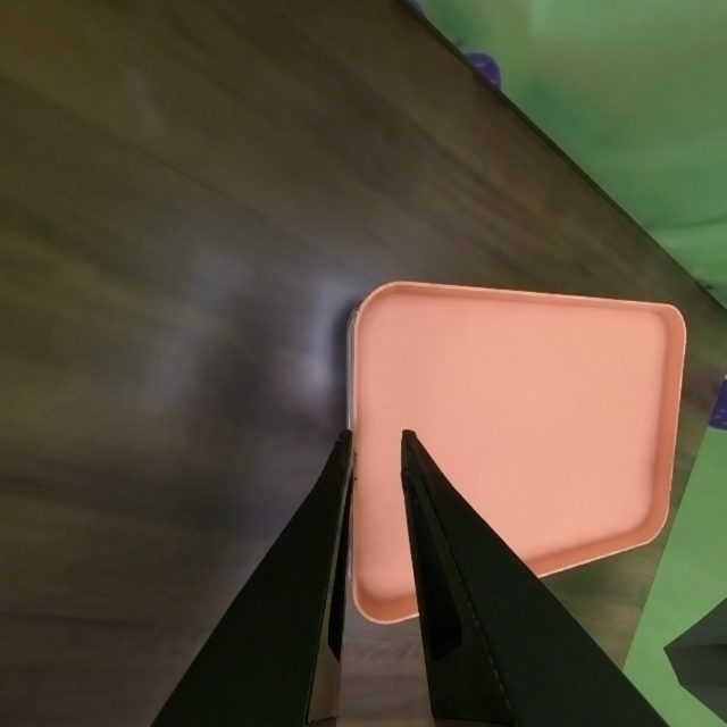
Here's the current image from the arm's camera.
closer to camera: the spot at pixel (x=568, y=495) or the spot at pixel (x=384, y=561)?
the spot at pixel (x=384, y=561)
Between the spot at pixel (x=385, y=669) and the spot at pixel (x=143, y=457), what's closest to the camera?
the spot at pixel (x=143, y=457)
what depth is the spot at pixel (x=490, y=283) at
218 mm
